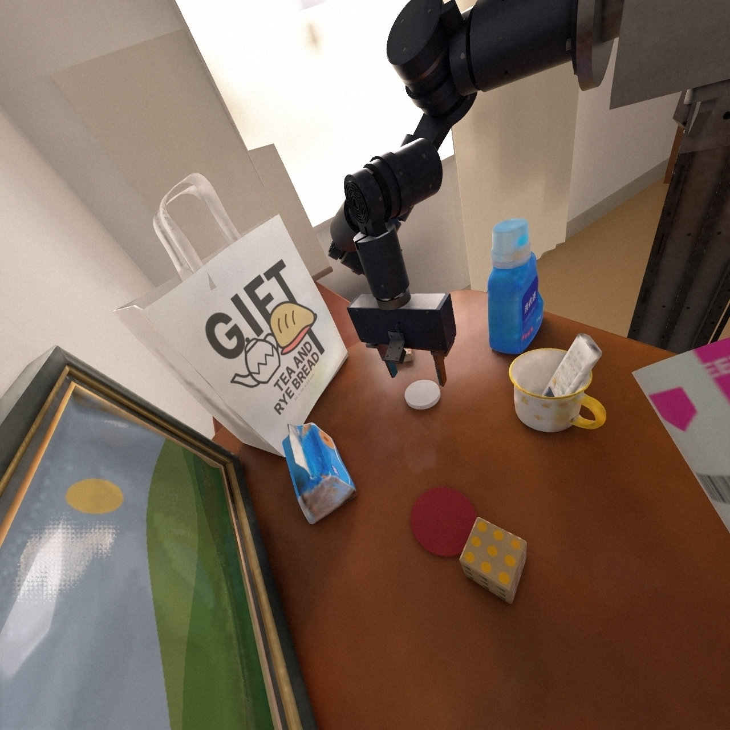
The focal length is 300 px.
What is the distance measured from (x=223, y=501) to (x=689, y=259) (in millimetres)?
1018

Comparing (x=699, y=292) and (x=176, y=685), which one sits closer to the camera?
(x=176, y=685)

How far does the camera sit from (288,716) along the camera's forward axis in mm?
304

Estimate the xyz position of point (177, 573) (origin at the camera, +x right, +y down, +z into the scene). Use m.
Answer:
(-0.200, 0.222, 0.321)

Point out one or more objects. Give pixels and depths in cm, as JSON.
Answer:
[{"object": "red round coaster", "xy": [443, 507], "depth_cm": 43.1}, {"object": "blue tissue pack", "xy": [321, 494], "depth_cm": 45.2}, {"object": "blue detergent jug", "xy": [510, 313], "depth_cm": 54.0}, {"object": "white remote control", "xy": [583, 344], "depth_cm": 40.2}, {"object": "white paper gift bag", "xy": [214, 319], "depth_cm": 47.5}, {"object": "white mug", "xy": [528, 365], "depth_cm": 48.2}]

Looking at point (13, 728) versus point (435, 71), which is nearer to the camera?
point (13, 728)

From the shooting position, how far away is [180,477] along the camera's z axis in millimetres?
449

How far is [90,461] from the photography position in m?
0.348

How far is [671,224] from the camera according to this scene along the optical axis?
1.920 ft

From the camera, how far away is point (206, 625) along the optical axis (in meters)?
0.305

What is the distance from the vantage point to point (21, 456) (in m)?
0.267

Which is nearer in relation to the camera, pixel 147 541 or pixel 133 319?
pixel 147 541

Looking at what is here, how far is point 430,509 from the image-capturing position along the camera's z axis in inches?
17.14

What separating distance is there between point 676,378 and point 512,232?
38.5cm

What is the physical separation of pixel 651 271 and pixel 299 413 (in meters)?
0.810

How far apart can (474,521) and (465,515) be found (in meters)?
0.013

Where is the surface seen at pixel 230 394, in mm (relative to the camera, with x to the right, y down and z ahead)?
(-220, 49, 494)

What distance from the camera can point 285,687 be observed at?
1.054ft
